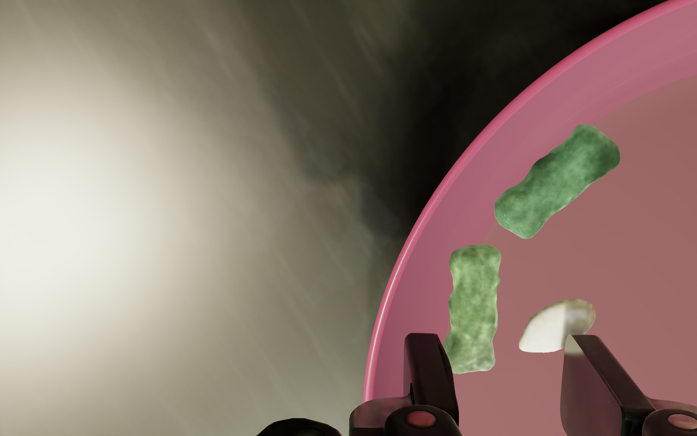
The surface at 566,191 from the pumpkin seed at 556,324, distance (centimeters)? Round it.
Measured in 3D, the distance from the surface at 566,191 to the pumpkin seed at 556,324 is 3 centimetres.

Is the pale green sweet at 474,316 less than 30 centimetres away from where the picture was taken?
yes

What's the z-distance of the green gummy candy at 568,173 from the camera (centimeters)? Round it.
The distance from the camera to the green gummy candy at 568,173 is 16 centimetres.

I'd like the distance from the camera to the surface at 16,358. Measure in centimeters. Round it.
The picture puts the surface at 16,358 at a depth of 18 centimetres.

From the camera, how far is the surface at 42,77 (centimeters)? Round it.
The distance from the camera to the surface at 42,77 is 17 centimetres.

